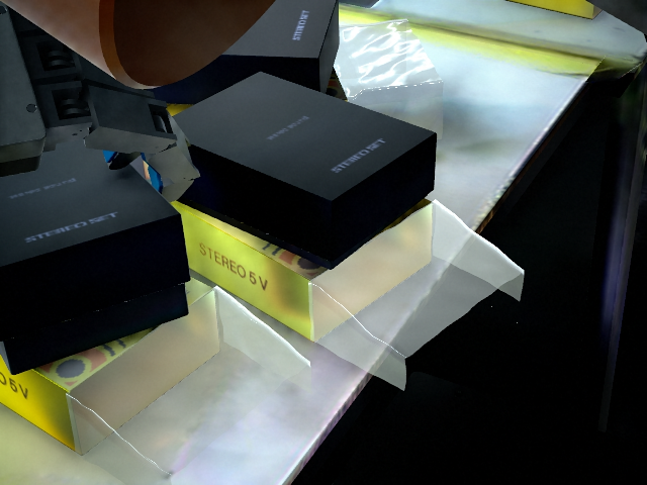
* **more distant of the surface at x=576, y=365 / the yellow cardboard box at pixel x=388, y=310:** surface at x=576, y=365
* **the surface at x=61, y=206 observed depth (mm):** 767
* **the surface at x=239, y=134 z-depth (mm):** 875
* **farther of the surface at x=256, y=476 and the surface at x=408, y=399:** surface at x=408, y=399
